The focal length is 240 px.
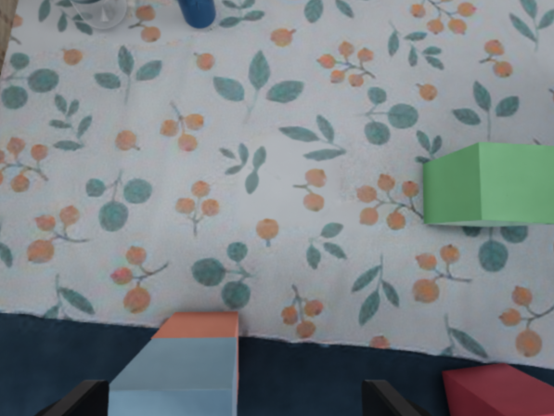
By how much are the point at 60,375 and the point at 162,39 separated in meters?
0.404

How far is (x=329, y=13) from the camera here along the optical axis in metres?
0.322

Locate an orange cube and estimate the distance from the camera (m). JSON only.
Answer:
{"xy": [205, 323], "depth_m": 0.224}

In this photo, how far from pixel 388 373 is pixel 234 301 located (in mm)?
184

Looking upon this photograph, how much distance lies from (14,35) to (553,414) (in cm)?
66.3

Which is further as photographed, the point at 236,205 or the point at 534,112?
the point at 534,112

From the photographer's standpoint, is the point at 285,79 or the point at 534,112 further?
the point at 534,112

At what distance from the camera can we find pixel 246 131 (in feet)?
0.950

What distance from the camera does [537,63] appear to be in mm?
350

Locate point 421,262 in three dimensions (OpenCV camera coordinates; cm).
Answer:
(15.9, 6.2, 29.9)

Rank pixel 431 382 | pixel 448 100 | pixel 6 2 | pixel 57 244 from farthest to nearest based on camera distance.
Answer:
pixel 6 2
pixel 448 100
pixel 431 382
pixel 57 244

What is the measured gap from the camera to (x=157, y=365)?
14.5 cm

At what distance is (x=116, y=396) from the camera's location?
4.64 inches

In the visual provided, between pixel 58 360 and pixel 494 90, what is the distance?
1.946 feet

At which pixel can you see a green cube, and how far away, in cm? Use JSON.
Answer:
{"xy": [466, 180], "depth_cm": 25.4}

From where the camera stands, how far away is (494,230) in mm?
315

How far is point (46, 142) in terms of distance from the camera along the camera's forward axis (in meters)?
0.255

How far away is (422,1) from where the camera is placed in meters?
0.341

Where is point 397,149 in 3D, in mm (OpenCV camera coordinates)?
(138, -69, 312)
